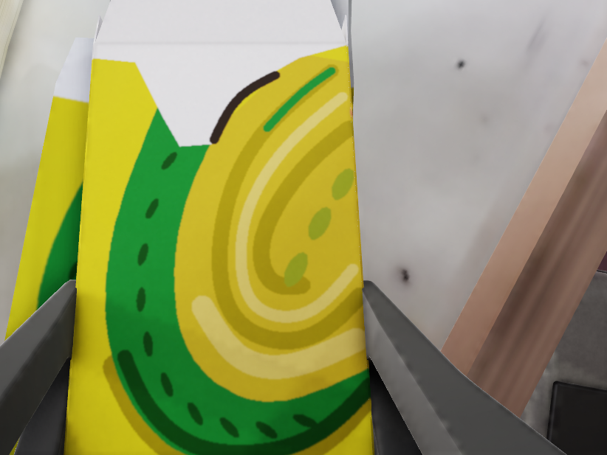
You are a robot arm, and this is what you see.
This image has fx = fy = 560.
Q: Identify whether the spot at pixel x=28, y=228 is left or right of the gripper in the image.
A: left
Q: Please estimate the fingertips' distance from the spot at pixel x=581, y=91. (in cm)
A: 19.9 centimeters
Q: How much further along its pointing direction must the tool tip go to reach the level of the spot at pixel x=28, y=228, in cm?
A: 1.8 centimeters
